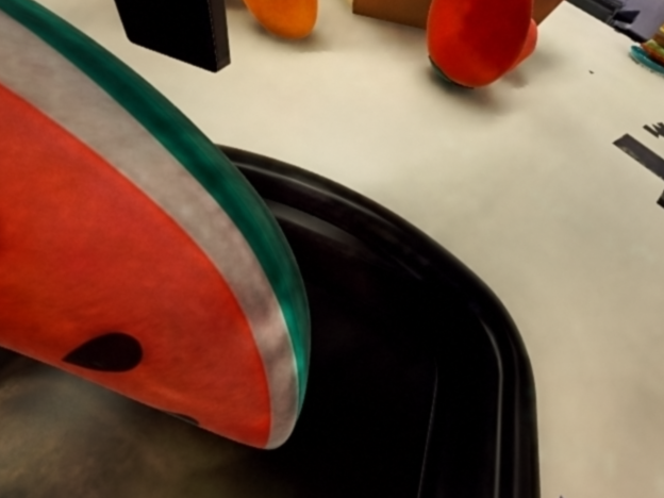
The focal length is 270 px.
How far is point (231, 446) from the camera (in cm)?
7.0
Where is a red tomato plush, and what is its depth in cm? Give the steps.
Location: (478, 28)
Endpoints: (432, 0), (530, 25)
Size in the image = √((530 − 432)² + (25 − 0)²) = 101 px
True size ≈ 7.2 cm
Distance from the camera = focal length × true size ÷ size in the image = 270 × 7.2 ÷ 101 = 19.2 cm
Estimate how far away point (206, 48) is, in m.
0.060
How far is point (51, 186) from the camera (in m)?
0.036
